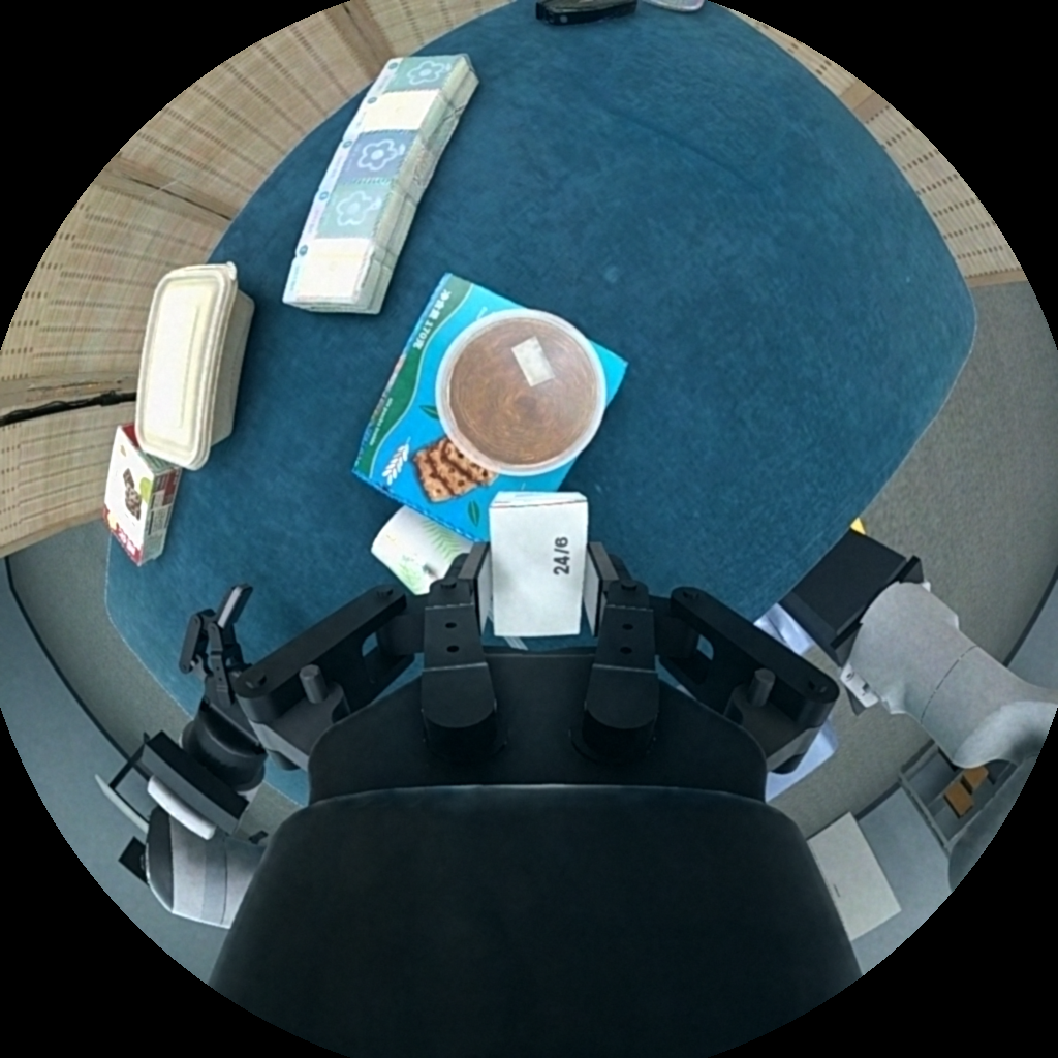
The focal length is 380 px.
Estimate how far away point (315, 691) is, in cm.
7.0
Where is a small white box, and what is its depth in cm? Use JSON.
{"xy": [554, 527], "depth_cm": 14.5}
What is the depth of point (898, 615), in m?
0.291
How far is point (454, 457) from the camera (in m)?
0.251
